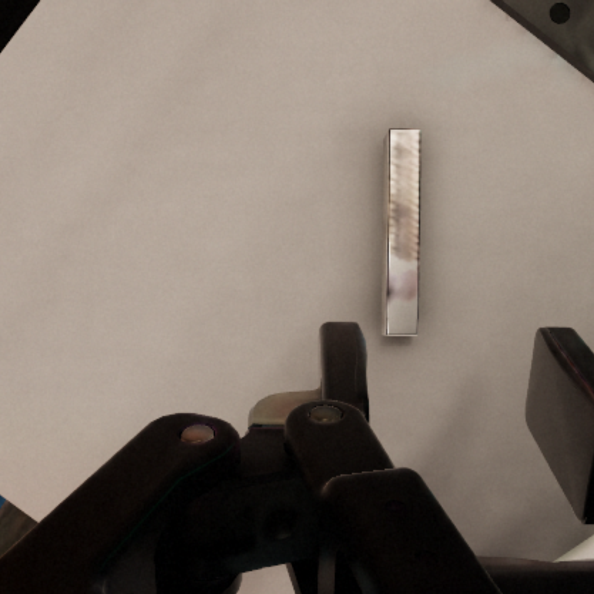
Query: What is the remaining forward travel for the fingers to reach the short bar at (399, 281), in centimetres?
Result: Something like 6.8 centimetres.
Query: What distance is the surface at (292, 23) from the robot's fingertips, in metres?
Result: Something like 0.126 metres.
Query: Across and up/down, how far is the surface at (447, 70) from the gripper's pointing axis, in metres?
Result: You'd move 0.015 metres to the right and 0.048 metres up.
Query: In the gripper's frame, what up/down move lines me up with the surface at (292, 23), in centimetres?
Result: It's 6.0 centimetres up.
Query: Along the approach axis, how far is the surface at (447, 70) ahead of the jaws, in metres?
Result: Roughly 0.103 metres.
